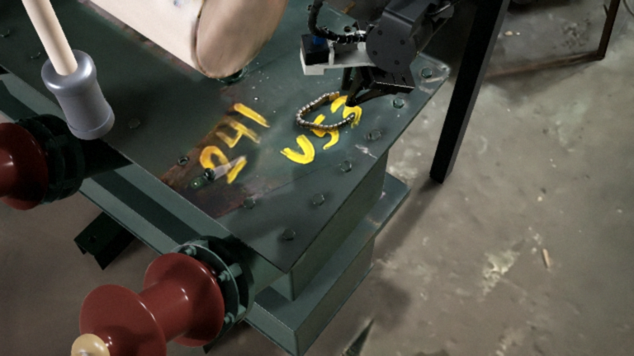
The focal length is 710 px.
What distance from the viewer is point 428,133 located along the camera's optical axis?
2.004m

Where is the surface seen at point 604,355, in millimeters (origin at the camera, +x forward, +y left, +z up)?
(1688, -687, -425)

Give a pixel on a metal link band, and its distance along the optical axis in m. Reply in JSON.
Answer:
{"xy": [330, 128], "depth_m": 1.034}

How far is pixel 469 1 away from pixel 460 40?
172mm

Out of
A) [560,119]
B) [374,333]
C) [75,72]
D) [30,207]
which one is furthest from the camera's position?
[560,119]

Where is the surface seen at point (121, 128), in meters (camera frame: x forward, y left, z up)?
(1.063, 0.294, 0.075)

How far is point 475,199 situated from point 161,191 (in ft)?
3.039

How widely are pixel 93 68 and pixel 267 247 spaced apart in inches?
13.82

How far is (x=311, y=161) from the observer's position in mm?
1021

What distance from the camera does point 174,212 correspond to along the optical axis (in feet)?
4.457

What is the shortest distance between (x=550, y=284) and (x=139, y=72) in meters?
1.177

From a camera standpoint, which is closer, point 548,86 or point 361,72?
point 361,72

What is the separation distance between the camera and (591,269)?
180.0cm

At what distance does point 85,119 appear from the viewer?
77.2 cm

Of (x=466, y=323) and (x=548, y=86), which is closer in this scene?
(x=466, y=323)

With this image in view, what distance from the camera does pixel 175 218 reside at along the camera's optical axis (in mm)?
1372

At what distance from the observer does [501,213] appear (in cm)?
187.7

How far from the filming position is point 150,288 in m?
0.928
